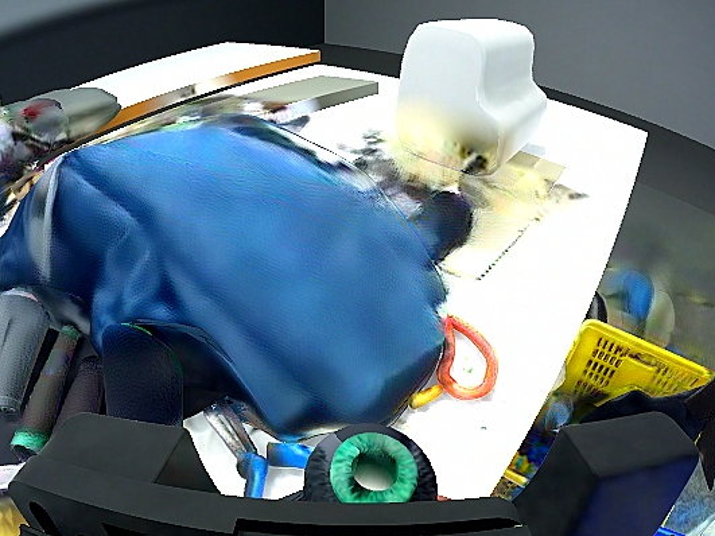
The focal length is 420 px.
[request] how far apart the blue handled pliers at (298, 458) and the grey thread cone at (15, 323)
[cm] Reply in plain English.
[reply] About 27.5 cm, straight-line.
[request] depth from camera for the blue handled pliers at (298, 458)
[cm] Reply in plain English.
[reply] Around 25.1 cm.
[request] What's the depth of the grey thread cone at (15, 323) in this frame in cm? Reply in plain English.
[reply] 28.5 cm or so.
